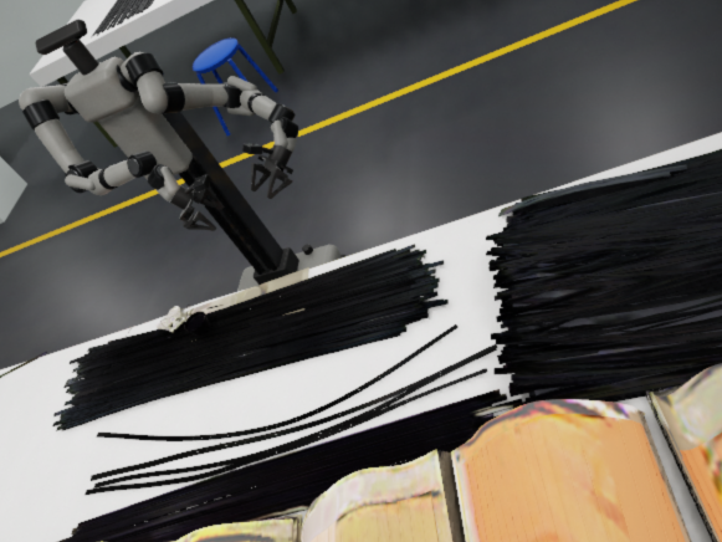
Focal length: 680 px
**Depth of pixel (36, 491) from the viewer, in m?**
1.65 m

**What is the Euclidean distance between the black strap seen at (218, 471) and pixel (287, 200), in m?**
2.28 m

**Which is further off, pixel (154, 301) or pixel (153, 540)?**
pixel (154, 301)

